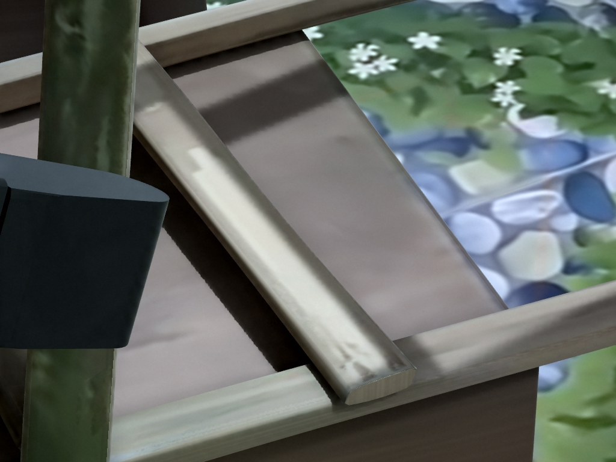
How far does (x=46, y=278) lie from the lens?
48.9 cm

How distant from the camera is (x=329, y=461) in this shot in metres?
0.699

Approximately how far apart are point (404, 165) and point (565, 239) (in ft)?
0.425

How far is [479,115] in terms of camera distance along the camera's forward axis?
1.462m

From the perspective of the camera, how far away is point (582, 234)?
4.433ft

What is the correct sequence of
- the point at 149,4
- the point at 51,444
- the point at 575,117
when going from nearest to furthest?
the point at 51,444, the point at 149,4, the point at 575,117

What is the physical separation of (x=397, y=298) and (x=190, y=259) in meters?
0.075

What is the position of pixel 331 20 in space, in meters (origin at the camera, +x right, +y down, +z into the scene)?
(0.009, -0.086, 0.860)

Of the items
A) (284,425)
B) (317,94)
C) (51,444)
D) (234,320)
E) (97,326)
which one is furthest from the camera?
(317,94)

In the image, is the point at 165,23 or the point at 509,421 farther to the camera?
the point at 165,23

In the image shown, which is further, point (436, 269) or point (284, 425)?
point (436, 269)

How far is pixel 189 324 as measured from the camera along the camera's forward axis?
2.335ft

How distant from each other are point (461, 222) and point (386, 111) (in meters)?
0.136

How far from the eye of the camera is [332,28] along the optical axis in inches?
61.23

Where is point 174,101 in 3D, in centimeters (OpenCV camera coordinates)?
(-4.9, -4.8, 77.7)

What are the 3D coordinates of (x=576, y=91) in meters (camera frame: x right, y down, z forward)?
(0.188, -0.098, 1.484)

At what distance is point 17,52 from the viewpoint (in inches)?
47.57

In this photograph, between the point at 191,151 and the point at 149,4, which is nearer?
the point at 191,151

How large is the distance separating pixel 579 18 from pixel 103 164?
1017 millimetres

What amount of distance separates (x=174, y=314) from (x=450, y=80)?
80.6cm

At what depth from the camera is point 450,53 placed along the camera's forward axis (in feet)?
5.007

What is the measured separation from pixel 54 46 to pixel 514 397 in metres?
0.221

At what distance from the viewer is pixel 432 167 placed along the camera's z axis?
55.61 inches
